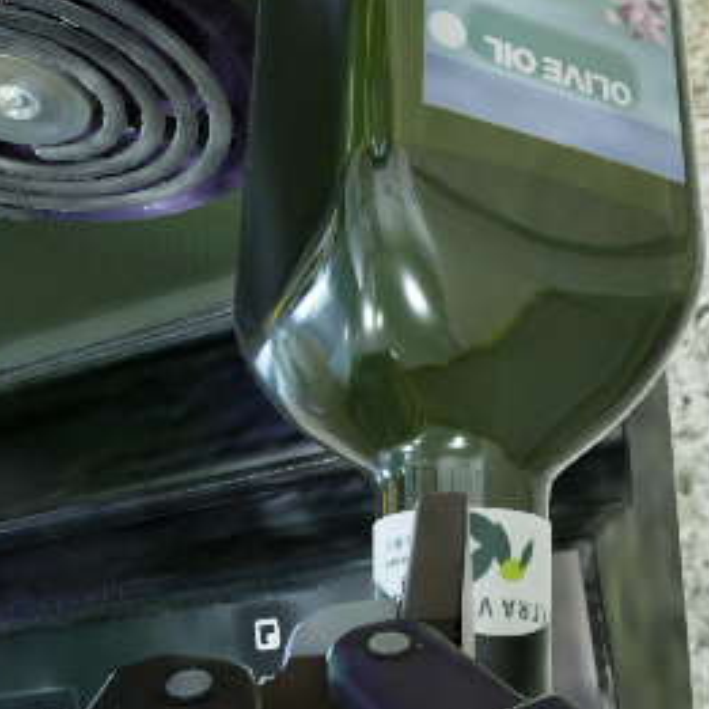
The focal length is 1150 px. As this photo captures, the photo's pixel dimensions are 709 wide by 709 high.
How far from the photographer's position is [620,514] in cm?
42.0

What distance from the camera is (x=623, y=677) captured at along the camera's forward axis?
39.1 cm

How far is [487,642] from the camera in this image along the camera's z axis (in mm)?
179

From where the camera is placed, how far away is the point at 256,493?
0.542m

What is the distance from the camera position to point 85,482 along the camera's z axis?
1.950ft

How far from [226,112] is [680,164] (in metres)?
0.244

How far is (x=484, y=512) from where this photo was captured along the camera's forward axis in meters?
0.187

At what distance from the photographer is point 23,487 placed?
2.037 feet

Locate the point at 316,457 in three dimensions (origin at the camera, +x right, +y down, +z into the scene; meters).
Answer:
(-0.015, 0.045, 0.509)

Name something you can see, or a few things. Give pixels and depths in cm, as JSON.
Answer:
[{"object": "dark green oil bottle", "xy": [476, 145], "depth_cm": 18.6}]

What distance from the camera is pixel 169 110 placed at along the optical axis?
18.98 inches

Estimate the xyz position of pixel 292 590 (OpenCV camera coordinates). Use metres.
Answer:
(-0.023, 0.094, 0.465)
